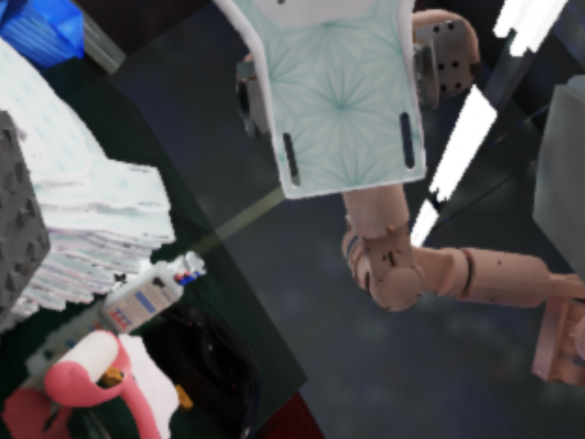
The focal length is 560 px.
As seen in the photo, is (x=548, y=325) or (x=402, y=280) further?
(x=548, y=325)

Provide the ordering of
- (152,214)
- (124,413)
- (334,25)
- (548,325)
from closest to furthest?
(334,25) < (152,214) < (124,413) < (548,325)

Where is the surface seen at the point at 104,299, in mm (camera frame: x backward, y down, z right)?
(-869, 120, -282)

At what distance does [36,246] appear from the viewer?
0.300 feet

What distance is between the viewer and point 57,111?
1.927 feet

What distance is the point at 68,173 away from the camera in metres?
0.529

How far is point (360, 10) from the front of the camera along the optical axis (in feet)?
0.789

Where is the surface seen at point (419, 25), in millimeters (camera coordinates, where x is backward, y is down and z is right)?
(-321, -113, 74)

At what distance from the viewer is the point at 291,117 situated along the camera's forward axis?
257 mm

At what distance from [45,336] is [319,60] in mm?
551

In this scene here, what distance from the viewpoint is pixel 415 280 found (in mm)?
660

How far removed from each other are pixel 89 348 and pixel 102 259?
124 mm

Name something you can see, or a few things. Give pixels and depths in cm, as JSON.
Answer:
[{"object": "grey bottle", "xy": [147, 302], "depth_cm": 83.1}, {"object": "pink lint roller", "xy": [74, 391], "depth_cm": 59.1}, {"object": "blue basket", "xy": [45, 34], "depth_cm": 122.1}]

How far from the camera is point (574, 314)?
2.581 feet

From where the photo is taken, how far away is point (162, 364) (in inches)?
35.87

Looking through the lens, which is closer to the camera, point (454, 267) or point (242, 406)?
point (454, 267)

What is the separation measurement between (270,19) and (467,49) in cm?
13.3

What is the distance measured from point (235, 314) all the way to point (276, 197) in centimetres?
61.5
